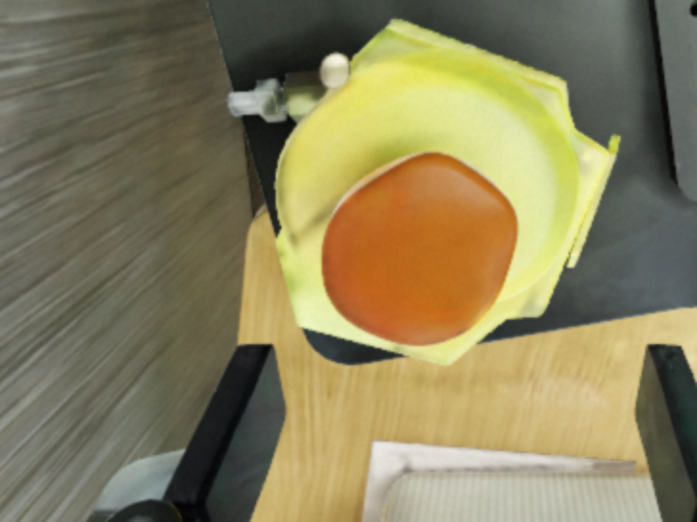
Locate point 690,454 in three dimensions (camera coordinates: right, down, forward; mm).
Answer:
(57, 33, 109)

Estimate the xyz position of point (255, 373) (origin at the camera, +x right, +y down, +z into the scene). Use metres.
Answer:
(-0.016, 0.021, 0.139)

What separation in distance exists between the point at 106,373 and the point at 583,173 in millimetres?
456

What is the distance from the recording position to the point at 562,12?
0.680ft

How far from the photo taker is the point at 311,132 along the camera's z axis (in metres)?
0.168

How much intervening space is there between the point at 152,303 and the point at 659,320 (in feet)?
1.369

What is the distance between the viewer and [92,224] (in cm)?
53.0

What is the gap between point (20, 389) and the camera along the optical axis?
1.524ft

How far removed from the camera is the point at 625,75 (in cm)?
21.0

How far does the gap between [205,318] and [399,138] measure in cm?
58.0

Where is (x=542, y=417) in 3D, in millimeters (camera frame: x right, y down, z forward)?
(111, 89, 387)

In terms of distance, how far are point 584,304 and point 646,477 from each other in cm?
19.0

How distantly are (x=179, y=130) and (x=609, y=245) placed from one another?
19.47 inches

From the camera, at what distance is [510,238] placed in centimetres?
14.3

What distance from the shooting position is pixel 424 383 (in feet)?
1.282

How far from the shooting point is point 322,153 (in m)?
0.167

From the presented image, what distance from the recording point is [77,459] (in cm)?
52.3
